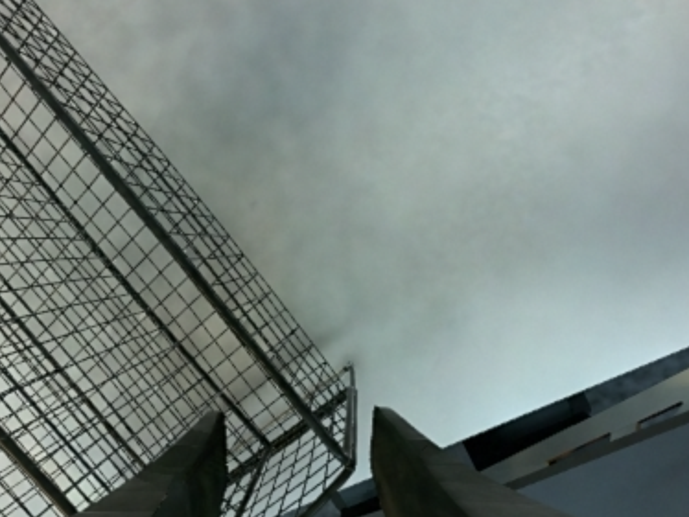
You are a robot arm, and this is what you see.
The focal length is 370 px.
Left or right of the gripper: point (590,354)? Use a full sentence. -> The side of the gripper that point (590,354) is on is the right.
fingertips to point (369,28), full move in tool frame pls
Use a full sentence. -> It's 45 mm to the right, 169 mm up and 150 mm forward.
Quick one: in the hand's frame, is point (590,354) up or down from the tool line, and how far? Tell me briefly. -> The gripper should go 19 mm down.
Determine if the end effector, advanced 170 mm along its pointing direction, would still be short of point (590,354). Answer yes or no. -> No
